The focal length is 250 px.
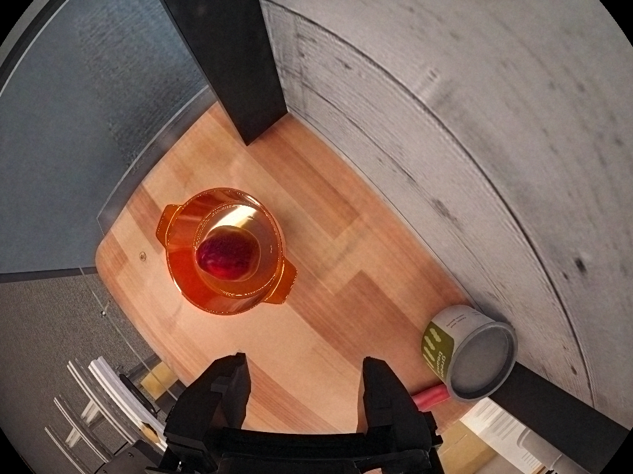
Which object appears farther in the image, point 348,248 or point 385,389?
point 348,248

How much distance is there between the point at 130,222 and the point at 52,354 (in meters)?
1.50

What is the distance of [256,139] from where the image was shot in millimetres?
193

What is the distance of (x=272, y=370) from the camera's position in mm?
190

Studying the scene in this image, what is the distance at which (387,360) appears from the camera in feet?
0.62

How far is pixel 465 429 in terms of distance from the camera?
282mm

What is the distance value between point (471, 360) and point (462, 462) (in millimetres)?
391

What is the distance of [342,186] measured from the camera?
0.19 metres

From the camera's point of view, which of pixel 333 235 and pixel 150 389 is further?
pixel 150 389

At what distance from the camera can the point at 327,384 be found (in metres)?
0.19

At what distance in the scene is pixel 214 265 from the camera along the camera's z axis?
142mm

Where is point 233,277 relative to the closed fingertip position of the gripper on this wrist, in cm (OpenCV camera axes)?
(-4.8, -3.6, 5.4)

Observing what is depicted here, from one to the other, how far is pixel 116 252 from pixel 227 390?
0.20 meters

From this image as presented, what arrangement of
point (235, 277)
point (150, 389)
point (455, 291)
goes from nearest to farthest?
point (235, 277)
point (455, 291)
point (150, 389)

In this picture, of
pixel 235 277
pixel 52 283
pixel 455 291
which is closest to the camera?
pixel 235 277

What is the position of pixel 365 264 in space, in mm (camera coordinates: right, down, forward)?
(37, 21, 190)

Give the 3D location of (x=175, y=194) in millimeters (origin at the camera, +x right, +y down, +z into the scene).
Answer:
(-121, -36, 193)

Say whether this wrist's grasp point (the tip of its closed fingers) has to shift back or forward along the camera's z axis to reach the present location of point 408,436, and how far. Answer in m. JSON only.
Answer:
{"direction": "back", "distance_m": 0.048}

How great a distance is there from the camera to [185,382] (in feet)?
0.63

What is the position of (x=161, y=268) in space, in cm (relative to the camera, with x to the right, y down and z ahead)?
(-13.6, 2.8, 19.3)

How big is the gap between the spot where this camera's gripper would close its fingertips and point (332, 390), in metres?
0.11

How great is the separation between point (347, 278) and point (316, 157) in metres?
0.10

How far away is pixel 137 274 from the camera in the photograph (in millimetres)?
193

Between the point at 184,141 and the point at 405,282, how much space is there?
223mm

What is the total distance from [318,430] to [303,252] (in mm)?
168

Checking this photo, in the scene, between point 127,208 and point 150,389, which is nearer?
point 127,208

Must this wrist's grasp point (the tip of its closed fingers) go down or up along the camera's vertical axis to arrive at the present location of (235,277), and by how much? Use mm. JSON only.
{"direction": "up", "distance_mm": 36}
